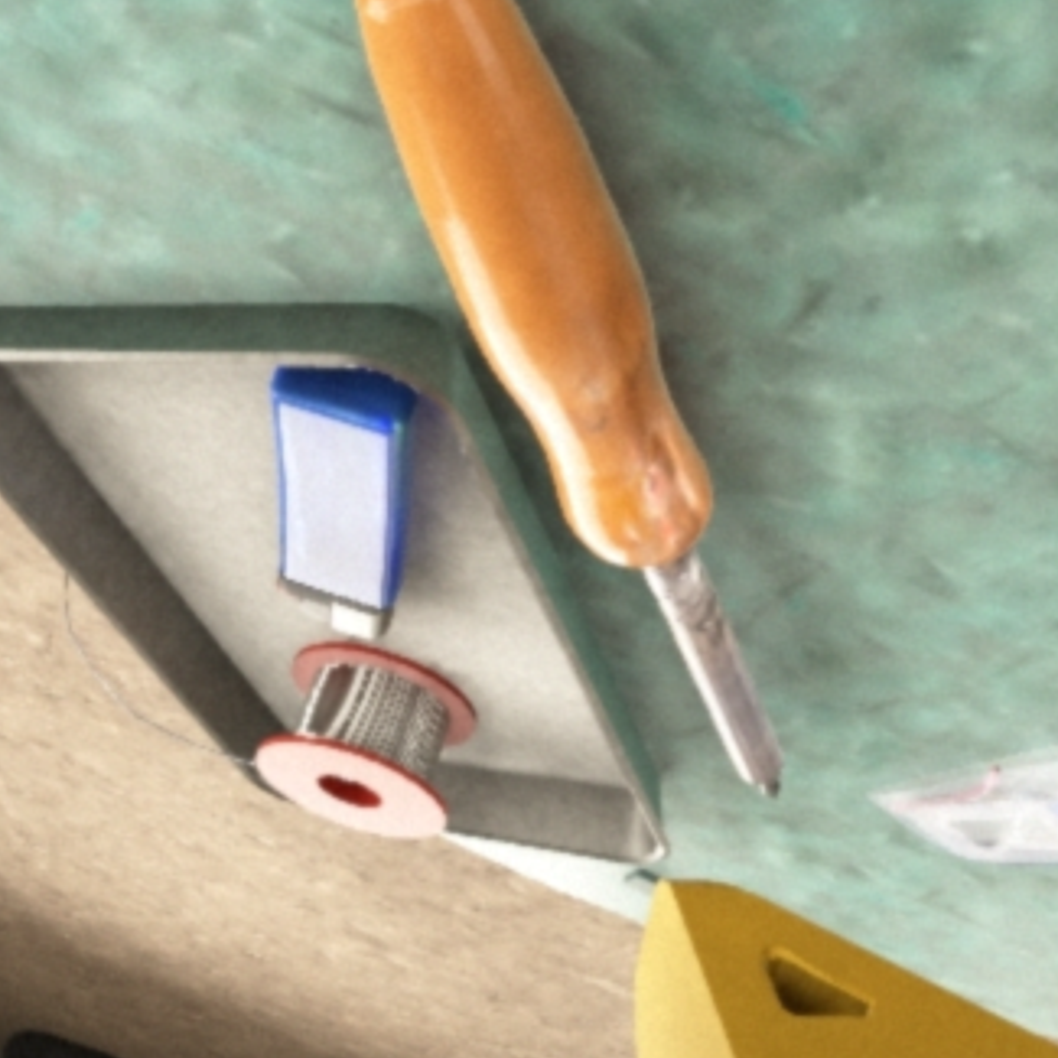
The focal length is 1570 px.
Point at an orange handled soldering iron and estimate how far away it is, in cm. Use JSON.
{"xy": [512, 174], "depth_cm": 19.2}
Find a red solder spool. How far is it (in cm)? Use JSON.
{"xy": [395, 747], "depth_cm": 35.1}
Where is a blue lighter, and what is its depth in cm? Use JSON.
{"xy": [333, 535], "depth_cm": 29.9}
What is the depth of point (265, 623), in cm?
36.8
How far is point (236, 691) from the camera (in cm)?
39.4
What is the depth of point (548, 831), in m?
0.38
